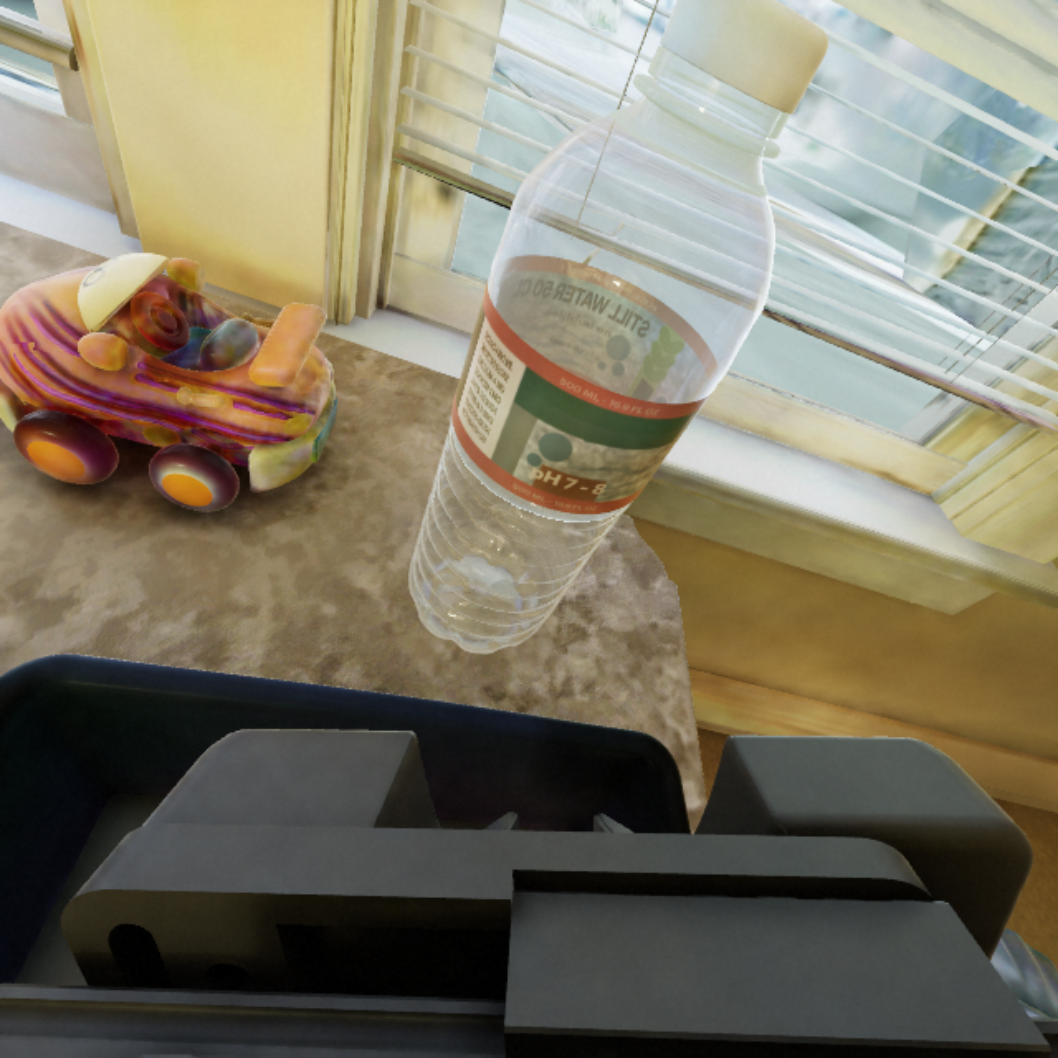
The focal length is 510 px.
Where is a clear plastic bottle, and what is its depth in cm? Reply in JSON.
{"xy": [586, 362], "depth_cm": 10.7}
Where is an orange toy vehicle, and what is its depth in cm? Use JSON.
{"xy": [223, 390], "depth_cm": 19.2}
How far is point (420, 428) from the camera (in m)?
0.285
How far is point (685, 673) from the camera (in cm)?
24.0
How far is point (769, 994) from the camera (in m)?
0.030
